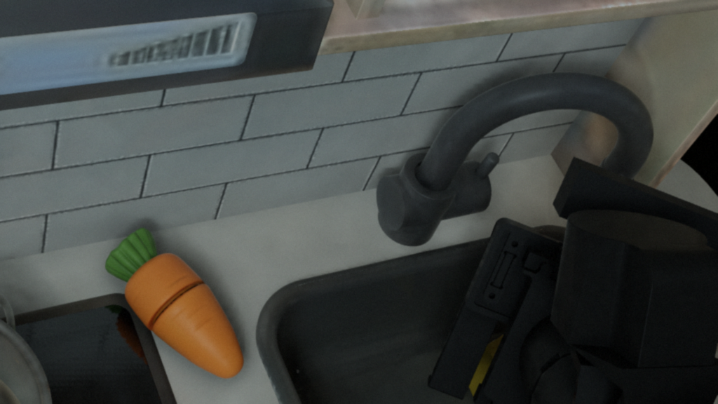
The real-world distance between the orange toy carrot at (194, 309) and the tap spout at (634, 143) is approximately 10.2 inches.
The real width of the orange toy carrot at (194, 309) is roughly 1.1 inches.
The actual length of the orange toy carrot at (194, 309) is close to 1.9 inches.
